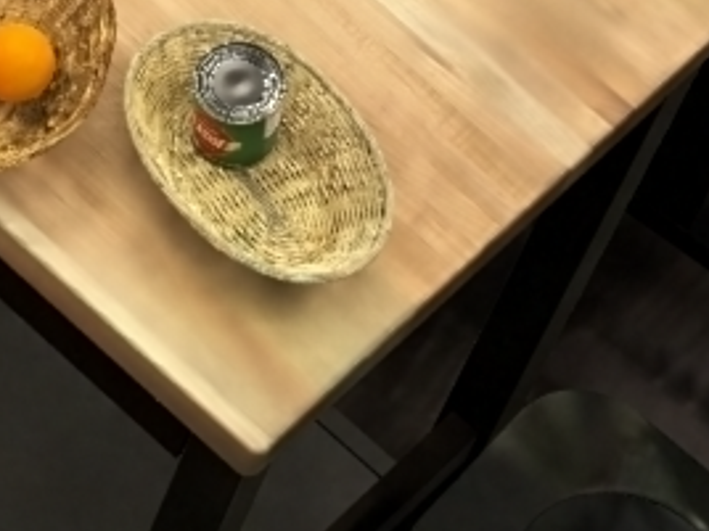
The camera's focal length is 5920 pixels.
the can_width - 0.06 metres.
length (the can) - 0.10 metres.
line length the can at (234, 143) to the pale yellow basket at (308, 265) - 0.10 metres.
